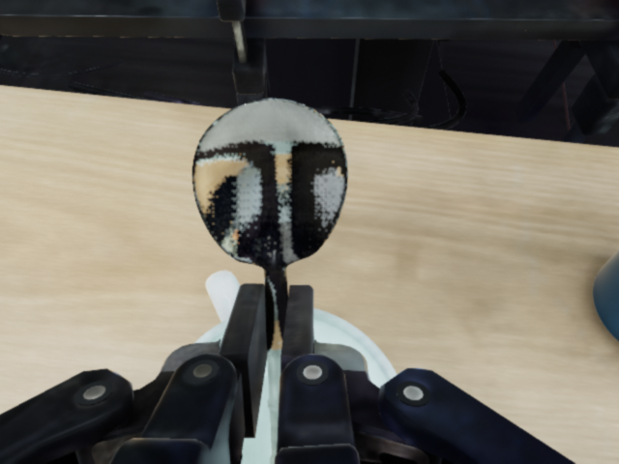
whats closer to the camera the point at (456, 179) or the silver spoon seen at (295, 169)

silver spoon seen at (295, 169)

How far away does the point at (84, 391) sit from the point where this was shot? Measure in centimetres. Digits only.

8.6

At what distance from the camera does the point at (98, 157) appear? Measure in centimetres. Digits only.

30.4

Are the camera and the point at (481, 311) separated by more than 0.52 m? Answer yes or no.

No.

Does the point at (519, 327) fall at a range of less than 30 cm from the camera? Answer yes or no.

Yes.

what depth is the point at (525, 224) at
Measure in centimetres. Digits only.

28.0

